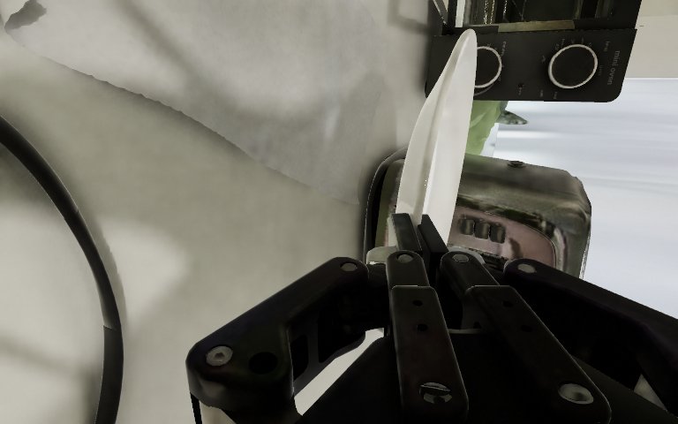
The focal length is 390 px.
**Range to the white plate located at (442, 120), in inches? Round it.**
Estimated at 10 in.

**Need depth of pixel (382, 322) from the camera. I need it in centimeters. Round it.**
12 cm, roughly.

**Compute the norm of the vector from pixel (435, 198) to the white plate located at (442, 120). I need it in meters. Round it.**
~0.06 m

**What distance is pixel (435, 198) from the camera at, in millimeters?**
About 288 mm.

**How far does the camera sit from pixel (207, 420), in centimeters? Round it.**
Roughly 8 cm.

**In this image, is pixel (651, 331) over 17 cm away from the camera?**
no

